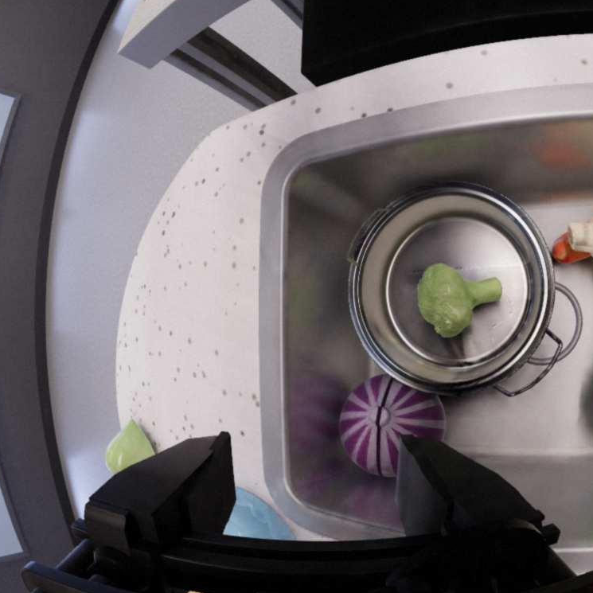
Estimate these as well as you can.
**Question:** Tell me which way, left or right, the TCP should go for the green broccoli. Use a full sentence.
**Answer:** Horizontally, the green broccoli is offset from the gripper to the right.

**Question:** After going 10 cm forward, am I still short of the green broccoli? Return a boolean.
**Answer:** False

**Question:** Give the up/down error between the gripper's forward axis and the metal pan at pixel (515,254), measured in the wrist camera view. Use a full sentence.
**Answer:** Looking through the wrist camera, the vertical separation between the gripper's forward line and the metal pan at pixel (515,254) is 7 cm up.

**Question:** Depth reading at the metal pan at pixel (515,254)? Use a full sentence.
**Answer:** The estimated depth of the metal pan at pixel (515,254) from the camera is 16 cm.

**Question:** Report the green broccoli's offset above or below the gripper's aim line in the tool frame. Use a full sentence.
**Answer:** Relative to where the jaws point in the wrist view, the green broccoli is 5 cm up.

